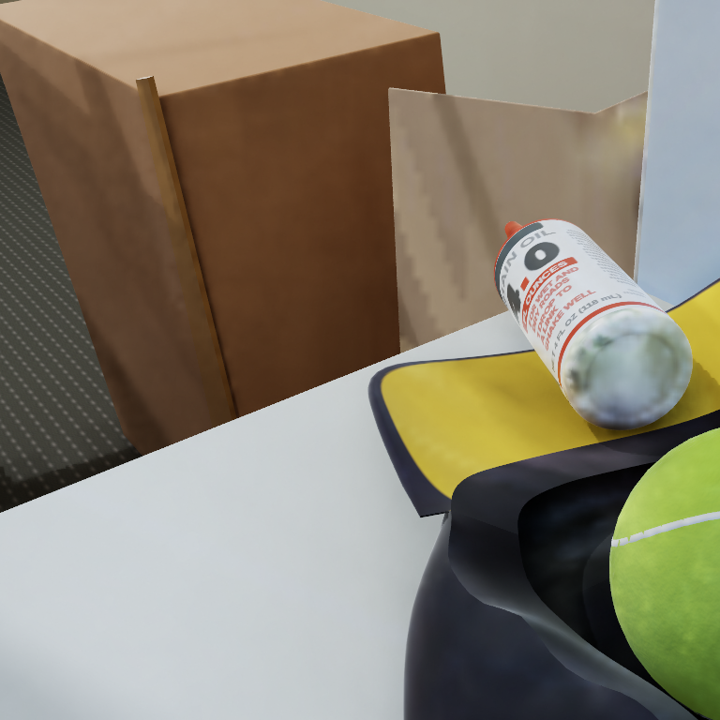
Question: how wide the white bottle at (564, 281) is? Measure in centimeters. Roughly is fine. Reply in plain English.
Answer: About 4 centimeters across.

Question: Camera-to-white bottle at (564, 281) range? Measure in centimeters. Roughly is fine. Reply in plain English.
Answer: Close to 35 centimeters.

